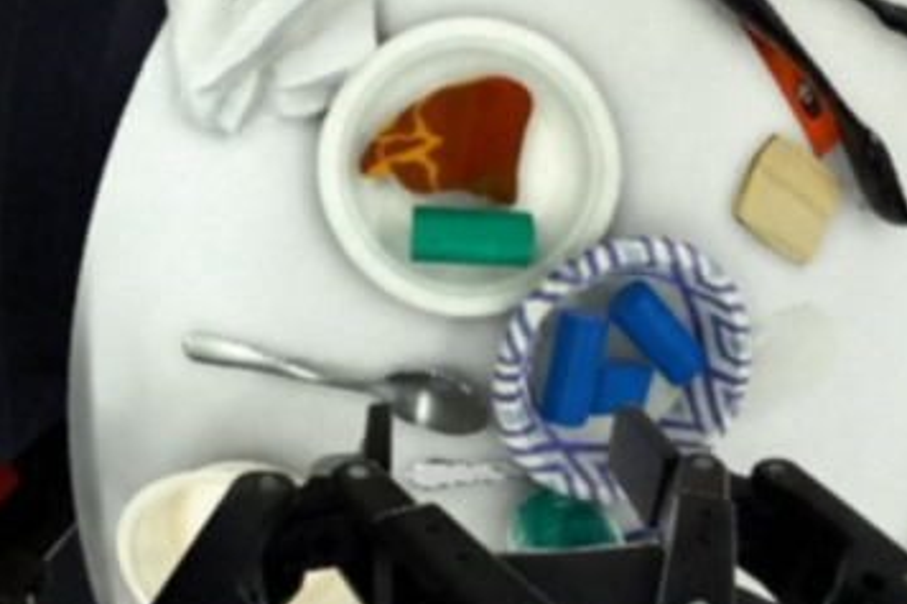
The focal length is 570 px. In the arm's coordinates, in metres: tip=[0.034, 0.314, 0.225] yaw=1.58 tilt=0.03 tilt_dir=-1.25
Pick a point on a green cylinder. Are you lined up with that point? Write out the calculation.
Green cylinder: at (510, 230)
Where the gripper would land: (464, 310)
Gap right in the image ≈ 0.019 m
Gap up in the image ≈ 0.043 m
Image right, in the arm's axes = (cos(yaw), sin(yaw)) = (cos(1.58), sin(1.58)) = (-0.009, 1.000)
Image up, in the arm's axes = (-sin(yaw), cos(yaw)) = (-1.000, -0.009)
Move = gap right × image right + gap up × image up = 0.019 × (-0.009, 1.000) + 0.043 × (-1.000, -0.009) = (-0.043, 0.019) m
New position = tip + move = (0.034, 0.314) + (-0.043, 0.019) = (-0.009, 0.333) m
Length of the move = √((-0.043)² + 0.019²) = 0.047 m
Lined up (within 0.02 m)? 0.047 ≥ 0.02, so no
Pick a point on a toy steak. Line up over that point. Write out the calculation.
Toy steak: at (482, 138)
Where the gripper would land: (464, 310)
Gap right in the image ≈ 0.006 m
Gap up in the image ≈ 0.087 m
Image right, in the arm's axes = (cos(yaw), sin(yaw)) = (cos(1.58), sin(1.58)) = (-0.009, 1.000)
Image up, in the arm's axes = (-sin(yaw), cos(yaw)) = (-1.000, -0.009)
Move = gap right × image right + gap up × image up = 0.006 × (-0.009, 1.000) + 0.087 × (-1.000, -0.009) = (-0.087, 0.005) m
New position = tip + move = (0.034, 0.314) + (-0.087, 0.005) = (-0.053, 0.319) m
Length of the move = √((-0.087)² + 0.005²) = 0.087 m
Lined up already (within 0.02 m)? 0.087 ≥ 0.02, so no
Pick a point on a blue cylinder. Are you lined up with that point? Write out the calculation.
Blue cylinder: at (589, 327)
Where the gripper would land: (464, 310)
Gap right in the image ≈ 0.063 m
Gap up in the image ≈ -0.004 m
Image right, in the arm's axes = (cos(yaw), sin(yaw)) = (cos(1.58), sin(1.58)) = (-0.009, 1.000)
Image up, in the arm's axes = (-sin(yaw), cos(yaw)) = (-1.000, -0.009)
Move = gap right × image right + gap up × image up = 0.063 × (-0.009, 1.000) + (-0.004) × (-1.000, -0.009) = (0.003, 0.063) m
New position = tip + move = (0.034, 0.314) + (0.003, 0.063) = (0.037, 0.377) m
Length of the move = √(0.003² + 0.063²) = 0.063 m
Lined up (within 0.02 m)? 0.063 ≥ 0.02, so no
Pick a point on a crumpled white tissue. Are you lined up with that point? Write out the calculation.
Crumpled white tissue: at (278, 19)
Where the gripper would land: (464, 310)
Gap right in the image ≈ -0.091 m
Gap up in the image ≈ 0.142 m
Image right, in the arm's axes = (cos(yaw), sin(yaw)) = (cos(1.58), sin(1.58)) = (-0.009, 1.000)
Image up, in the arm's axes = (-sin(yaw), cos(yaw)) = (-1.000, -0.009)
Move = gap right × image right + gap up × image up = -0.091 × (-0.009, 1.000) + 0.142 × (-1.000, -0.009) = (-0.141, -0.092) m
New position = tip + move = (0.034, 0.314) + (-0.141, -0.092) = (-0.107, 0.222) m
Length of the move = √((-0.141)² + (-0.092)²) = 0.168 m
Lined up (within 0.02 m)? 0.168 ≥ 0.02, so no
